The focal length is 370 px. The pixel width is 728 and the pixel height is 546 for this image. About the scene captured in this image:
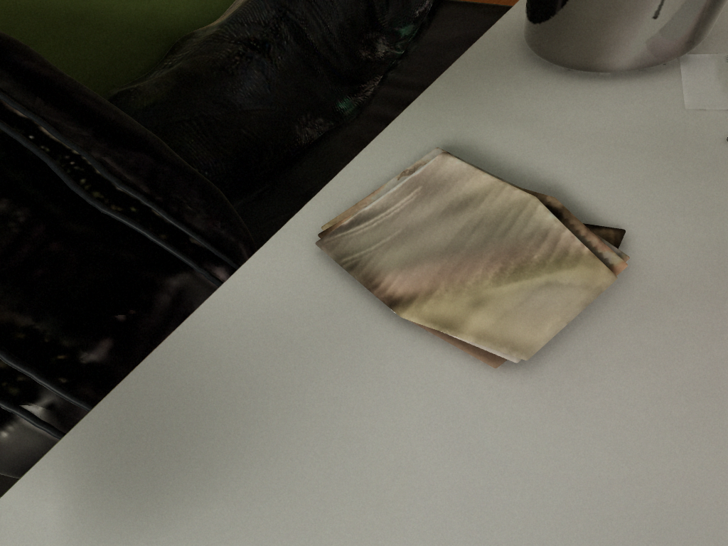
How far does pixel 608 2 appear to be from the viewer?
277 mm

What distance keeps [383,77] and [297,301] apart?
700 millimetres

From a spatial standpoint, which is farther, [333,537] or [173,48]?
[173,48]

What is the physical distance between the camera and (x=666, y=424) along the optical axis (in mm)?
172

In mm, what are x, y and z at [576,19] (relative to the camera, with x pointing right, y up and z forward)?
(172, 205, 297)

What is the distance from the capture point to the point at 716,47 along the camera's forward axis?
1.028 ft

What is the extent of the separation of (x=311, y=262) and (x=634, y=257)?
207mm

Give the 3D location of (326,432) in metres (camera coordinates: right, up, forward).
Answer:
(-0.020, -0.087, 0.199)

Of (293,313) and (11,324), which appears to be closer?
(293,313)

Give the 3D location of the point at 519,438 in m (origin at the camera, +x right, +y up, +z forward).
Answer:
(0.076, -0.081, 0.180)

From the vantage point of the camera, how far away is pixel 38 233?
0.308 metres

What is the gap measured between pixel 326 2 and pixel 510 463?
0.788m

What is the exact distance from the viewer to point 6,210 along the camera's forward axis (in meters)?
0.304

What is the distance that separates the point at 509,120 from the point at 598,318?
0.189 m

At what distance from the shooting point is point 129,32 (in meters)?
0.628

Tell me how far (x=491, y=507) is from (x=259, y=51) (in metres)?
0.694

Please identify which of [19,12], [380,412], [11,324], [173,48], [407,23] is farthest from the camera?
[407,23]

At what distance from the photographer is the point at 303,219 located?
0.294 m

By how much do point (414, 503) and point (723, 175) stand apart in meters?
0.283

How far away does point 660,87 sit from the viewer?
300 mm

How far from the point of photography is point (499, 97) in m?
0.333

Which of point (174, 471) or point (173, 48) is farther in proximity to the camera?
point (173, 48)

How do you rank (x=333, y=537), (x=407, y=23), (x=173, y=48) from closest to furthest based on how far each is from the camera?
(x=333, y=537)
(x=173, y=48)
(x=407, y=23)
